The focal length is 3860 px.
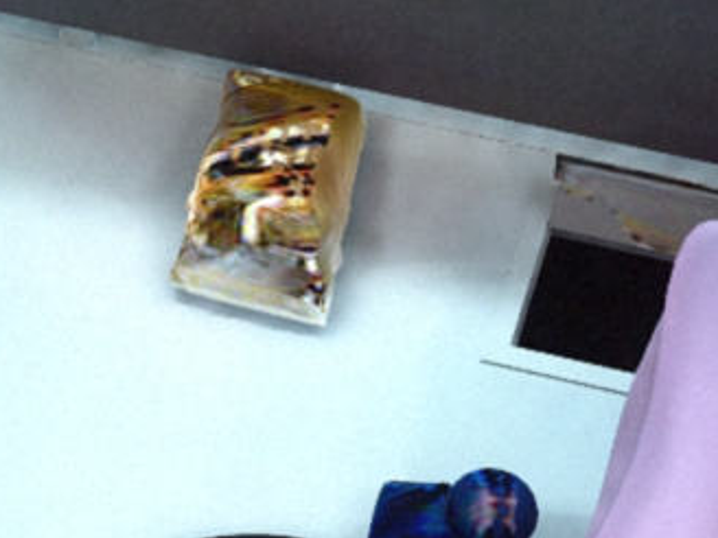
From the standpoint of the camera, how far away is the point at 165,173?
2307mm

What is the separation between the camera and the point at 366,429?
7.250 ft

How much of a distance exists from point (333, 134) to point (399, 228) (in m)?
0.07

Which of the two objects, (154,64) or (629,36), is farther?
(154,64)

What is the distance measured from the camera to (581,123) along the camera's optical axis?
2.27 m

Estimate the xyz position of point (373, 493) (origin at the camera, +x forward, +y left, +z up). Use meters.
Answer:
(2.188, -0.008, -0.127)

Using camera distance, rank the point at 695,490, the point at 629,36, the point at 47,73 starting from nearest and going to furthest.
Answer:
1. the point at 695,490
2. the point at 629,36
3. the point at 47,73

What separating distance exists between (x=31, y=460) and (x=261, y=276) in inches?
6.68

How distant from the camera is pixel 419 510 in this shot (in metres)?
2.12

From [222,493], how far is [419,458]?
11.4 cm

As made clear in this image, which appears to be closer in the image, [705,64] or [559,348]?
[705,64]

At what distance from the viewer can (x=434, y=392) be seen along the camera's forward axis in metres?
2.22

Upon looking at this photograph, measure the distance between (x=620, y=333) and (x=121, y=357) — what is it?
32.3 centimetres

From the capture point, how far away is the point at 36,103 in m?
2.34

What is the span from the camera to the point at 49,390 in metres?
2.23

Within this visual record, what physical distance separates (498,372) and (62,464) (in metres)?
0.26

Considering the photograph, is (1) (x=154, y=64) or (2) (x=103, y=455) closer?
(2) (x=103, y=455)

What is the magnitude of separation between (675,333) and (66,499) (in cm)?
43.2

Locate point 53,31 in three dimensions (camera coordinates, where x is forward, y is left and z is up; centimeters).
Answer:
(236.5, 18.8, 14.6)

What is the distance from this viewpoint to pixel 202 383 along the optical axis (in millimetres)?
2229

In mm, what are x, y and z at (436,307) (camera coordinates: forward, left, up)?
(2252, -45, -22)

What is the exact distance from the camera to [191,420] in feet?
7.27

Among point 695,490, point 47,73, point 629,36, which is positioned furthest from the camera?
point 47,73
